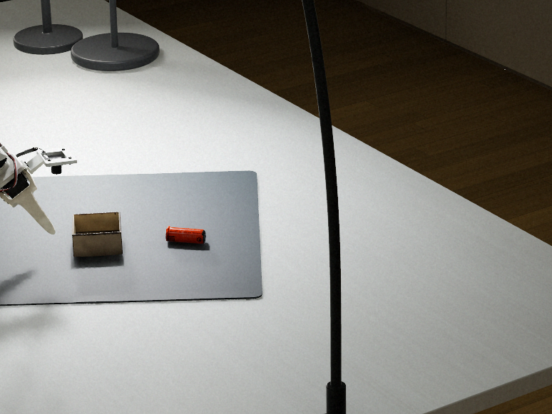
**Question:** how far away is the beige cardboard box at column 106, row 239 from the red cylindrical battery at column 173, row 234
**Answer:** 0.3 ft or so.

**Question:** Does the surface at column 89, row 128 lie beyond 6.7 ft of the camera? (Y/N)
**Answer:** Y.

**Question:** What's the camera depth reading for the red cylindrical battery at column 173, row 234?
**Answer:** 8.3 ft.

